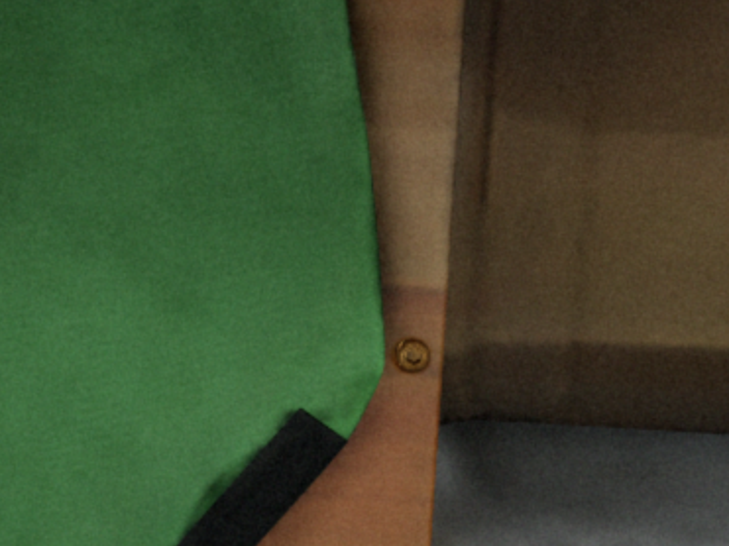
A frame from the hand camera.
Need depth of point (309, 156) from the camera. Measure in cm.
28.4 centimeters
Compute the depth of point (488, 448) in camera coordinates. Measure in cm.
37.3 centimeters
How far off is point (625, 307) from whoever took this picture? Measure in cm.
38.4 centimeters
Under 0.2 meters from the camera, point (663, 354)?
no
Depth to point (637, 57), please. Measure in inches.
14.7 inches
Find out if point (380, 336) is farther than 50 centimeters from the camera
no
